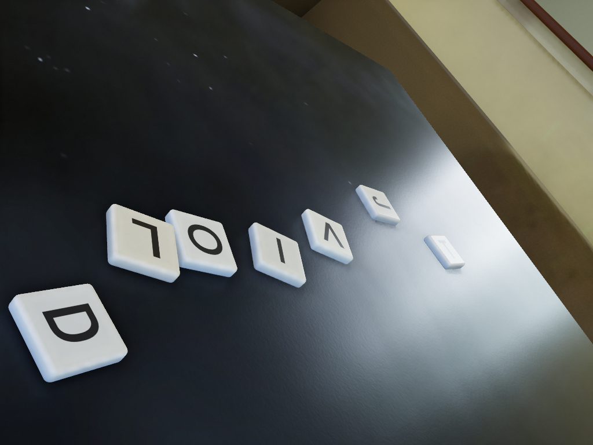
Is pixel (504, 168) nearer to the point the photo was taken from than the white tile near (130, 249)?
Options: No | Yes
No
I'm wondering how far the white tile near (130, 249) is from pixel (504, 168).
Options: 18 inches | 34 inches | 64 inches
64 inches
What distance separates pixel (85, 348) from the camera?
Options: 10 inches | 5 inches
5 inches
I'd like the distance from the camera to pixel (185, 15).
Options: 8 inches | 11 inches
11 inches
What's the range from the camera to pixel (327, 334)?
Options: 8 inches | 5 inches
8 inches
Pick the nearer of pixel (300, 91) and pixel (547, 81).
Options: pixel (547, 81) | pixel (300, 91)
pixel (300, 91)
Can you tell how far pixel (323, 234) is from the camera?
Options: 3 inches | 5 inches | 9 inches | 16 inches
9 inches
